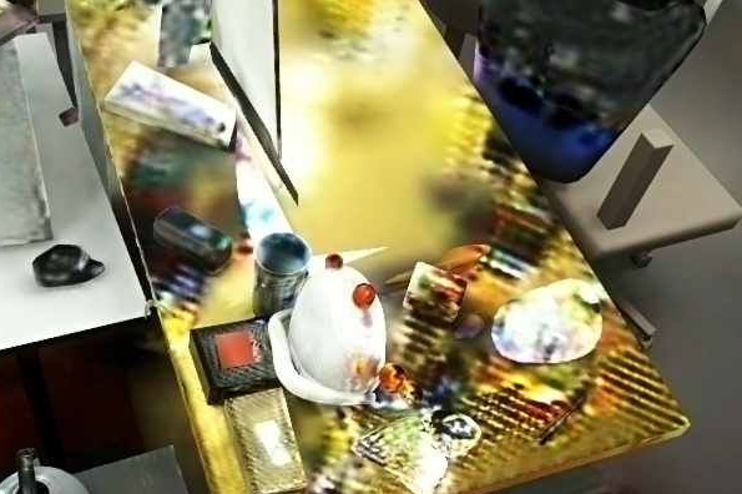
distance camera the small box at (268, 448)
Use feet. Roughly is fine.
4ft
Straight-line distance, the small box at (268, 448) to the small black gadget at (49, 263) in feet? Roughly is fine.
2ft
